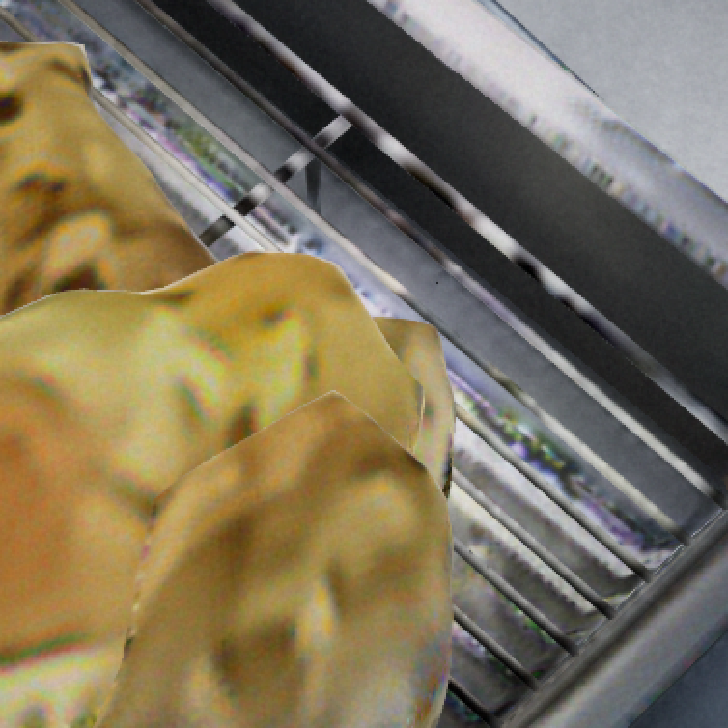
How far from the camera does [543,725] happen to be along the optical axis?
612 millimetres

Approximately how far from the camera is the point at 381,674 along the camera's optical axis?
1.894ft

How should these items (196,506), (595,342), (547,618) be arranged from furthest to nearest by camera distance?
(595,342)
(547,618)
(196,506)

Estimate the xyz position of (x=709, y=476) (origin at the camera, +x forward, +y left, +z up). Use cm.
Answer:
(68.5, -6.8, -2.2)

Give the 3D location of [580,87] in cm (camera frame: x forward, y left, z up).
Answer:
(67.7, -4.2, 5.3)

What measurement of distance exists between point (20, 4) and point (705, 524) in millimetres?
189

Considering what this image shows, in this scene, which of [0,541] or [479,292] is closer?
[0,541]

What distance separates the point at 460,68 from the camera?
0.682 meters

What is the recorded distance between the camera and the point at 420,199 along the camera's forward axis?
707 mm

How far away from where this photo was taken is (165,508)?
588mm

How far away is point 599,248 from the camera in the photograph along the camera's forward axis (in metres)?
0.677

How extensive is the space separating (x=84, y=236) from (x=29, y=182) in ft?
0.051

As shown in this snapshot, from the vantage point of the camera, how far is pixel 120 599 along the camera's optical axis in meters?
0.584

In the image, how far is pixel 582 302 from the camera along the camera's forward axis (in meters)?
0.674

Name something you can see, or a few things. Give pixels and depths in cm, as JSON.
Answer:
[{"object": "puffy golden food", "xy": [290, 524], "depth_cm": 58.3}]

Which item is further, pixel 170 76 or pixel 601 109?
pixel 170 76

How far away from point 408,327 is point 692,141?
2.381 feet

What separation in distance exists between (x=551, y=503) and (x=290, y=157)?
0.086 m
